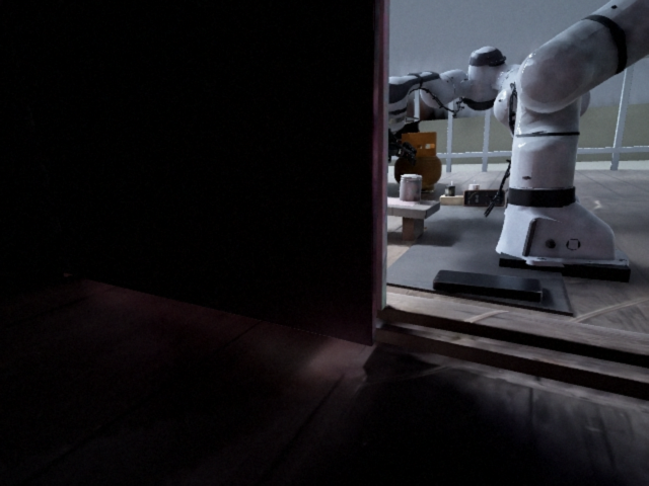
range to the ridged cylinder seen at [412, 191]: 98.2 cm.
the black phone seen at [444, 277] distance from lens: 62.1 cm.
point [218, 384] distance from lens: 39.0 cm.
